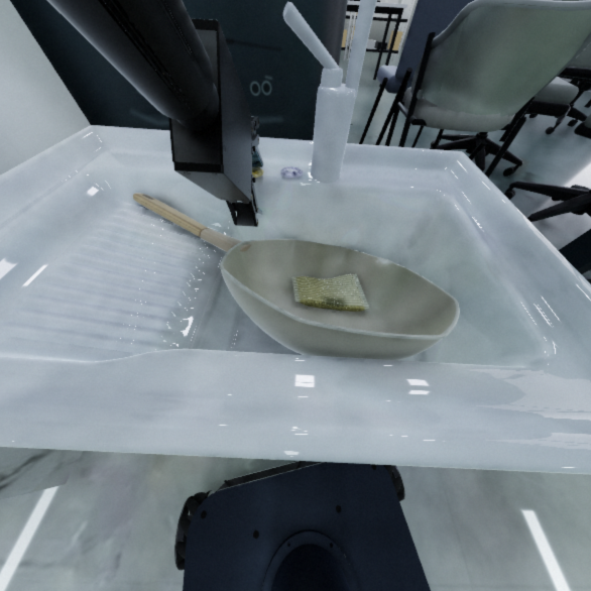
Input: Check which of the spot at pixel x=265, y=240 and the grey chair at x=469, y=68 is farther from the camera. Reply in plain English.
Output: The grey chair at x=469, y=68 sits farther back.
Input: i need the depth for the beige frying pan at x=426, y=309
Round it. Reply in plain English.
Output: I'd say 28 cm.
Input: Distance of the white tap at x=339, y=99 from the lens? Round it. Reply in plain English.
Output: Roughly 25 cm.
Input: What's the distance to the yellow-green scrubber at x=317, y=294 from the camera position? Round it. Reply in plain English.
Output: The camera is 34 cm from the yellow-green scrubber at x=317, y=294.
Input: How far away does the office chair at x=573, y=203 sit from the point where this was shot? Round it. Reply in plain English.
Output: Close to 97 cm.
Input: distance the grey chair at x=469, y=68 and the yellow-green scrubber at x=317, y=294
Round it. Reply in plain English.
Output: Straight line: 108 cm.
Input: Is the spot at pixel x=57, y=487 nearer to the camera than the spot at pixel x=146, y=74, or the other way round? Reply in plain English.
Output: The spot at pixel x=146, y=74, I think.
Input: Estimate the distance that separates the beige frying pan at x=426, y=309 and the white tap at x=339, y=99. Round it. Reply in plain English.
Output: Somewhere around 30 cm.
